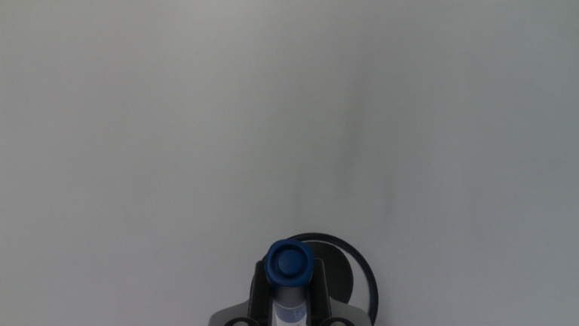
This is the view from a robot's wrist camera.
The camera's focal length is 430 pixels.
The distance between the lens and point <414, 173> is four hundred fourteen millimetres.
As far as I can tell, point <24, 269> is four hundred nine millimetres from the camera.
Relative to the camera, point <311, 194> sits at a depth of four hundred thirteen millimetres.
